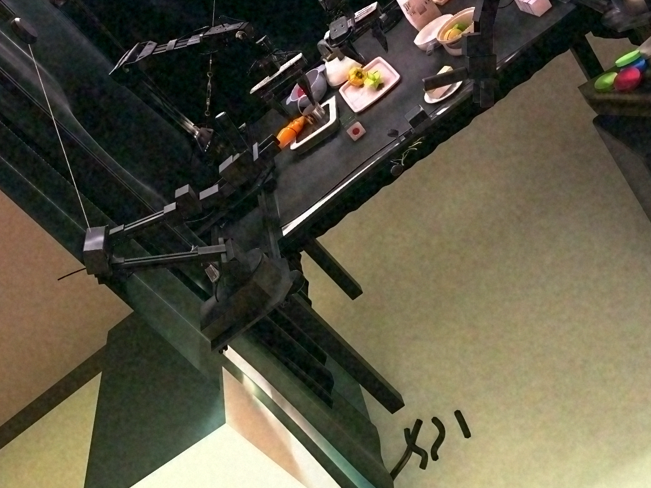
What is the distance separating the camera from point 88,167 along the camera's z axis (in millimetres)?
1571

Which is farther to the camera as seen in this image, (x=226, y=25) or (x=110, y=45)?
(x=110, y=45)

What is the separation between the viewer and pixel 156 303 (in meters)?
1.510

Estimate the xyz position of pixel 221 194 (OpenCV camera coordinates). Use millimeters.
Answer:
(-200, -96, 1399)

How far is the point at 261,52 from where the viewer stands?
5.401ft

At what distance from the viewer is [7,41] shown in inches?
64.25

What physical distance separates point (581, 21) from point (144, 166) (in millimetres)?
1494

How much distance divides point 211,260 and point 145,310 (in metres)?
0.171

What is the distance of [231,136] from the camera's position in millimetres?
1359

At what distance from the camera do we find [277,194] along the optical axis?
1856 mm

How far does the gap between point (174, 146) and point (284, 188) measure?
0.461 m

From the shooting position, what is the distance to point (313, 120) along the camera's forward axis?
1911 millimetres

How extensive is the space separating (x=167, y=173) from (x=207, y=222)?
0.653 ft

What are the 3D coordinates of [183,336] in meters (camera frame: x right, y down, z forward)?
(-0.301, 0.195, 1.534)

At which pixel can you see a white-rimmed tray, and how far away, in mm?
[310,131], 1901 mm

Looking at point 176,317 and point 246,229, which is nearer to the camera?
point 176,317

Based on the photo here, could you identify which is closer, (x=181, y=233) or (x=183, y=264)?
(x=183, y=264)

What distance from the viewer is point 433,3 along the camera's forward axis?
193.0 centimetres
